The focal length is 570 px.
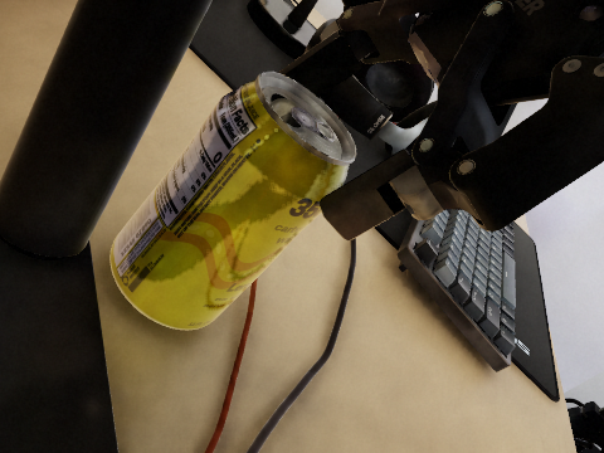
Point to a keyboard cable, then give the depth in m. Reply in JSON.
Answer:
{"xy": [261, 438], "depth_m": 0.253}

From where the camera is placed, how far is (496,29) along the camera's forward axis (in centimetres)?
20.2

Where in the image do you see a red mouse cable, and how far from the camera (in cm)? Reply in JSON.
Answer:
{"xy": [218, 429], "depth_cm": 25.5}

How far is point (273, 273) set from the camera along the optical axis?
37.6 centimetres

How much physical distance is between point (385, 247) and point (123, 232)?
299mm

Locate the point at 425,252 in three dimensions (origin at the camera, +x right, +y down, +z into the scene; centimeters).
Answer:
(10.2, 2.1, 47.8)

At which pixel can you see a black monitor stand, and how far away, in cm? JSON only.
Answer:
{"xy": [24, 402], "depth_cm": 18.4}

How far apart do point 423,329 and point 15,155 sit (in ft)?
1.135

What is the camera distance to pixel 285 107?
247mm

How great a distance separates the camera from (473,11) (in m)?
0.223

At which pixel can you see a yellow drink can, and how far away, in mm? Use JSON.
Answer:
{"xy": [269, 190], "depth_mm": 225}

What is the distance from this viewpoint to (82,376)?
203 mm

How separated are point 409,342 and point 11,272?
0.304 m

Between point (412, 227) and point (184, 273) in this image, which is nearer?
point (184, 273)

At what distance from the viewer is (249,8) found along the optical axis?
0.700 metres

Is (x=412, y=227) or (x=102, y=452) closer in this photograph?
(x=102, y=452)

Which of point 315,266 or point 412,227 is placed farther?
point 412,227

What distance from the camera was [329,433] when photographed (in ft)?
1.020

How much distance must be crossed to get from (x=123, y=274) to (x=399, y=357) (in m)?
0.224

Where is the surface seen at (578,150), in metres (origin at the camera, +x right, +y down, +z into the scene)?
(0.085, -0.023, 0.180)

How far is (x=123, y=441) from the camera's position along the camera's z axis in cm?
22.7
